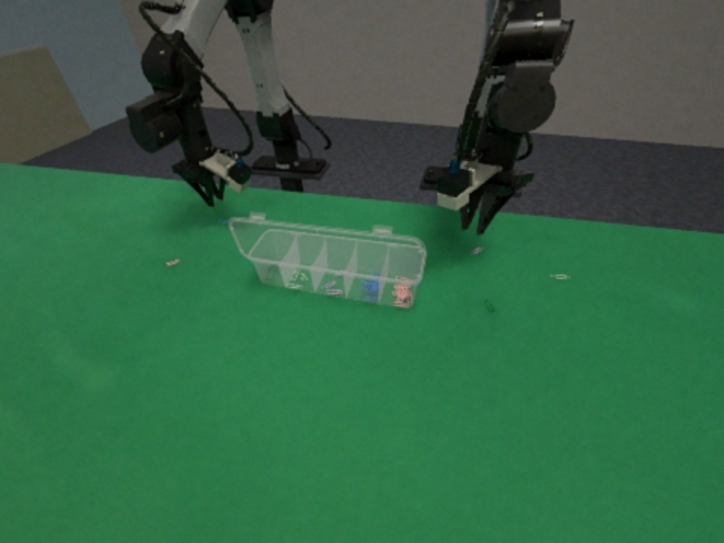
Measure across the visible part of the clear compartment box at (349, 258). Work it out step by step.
Real span ≈ 27.8 cm
Edges: (234, 238), (423, 271)
Apparent span = sqrt((423 - 234)^2 + (271 - 238)^2) = 192 px
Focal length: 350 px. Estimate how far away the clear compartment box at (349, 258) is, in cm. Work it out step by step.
Distance from the camera = focal length * real span / apparent span = 350 * 27.8 / 192 = 50.7 cm
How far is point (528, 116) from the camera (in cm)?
38.9
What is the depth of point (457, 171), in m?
0.443
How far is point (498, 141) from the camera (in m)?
0.466
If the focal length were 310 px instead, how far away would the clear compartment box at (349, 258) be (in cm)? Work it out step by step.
Distance from the camera = focal length * real span / apparent span = 310 * 27.8 / 192 = 44.9 cm
